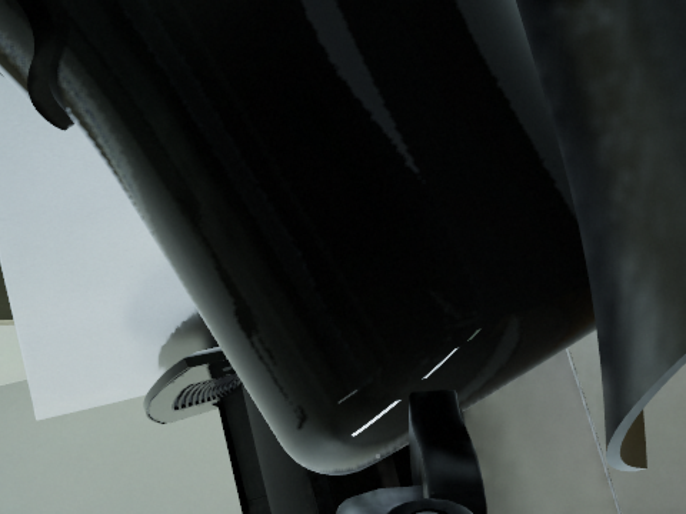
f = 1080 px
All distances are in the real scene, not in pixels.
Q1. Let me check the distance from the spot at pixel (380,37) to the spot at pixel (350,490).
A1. About 55.9cm

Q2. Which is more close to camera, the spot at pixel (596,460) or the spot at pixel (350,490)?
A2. The spot at pixel (596,460)

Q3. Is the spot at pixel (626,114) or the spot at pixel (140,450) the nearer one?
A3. The spot at pixel (626,114)

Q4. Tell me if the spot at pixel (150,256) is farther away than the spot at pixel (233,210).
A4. Yep

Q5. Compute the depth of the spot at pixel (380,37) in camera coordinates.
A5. About 27.2cm

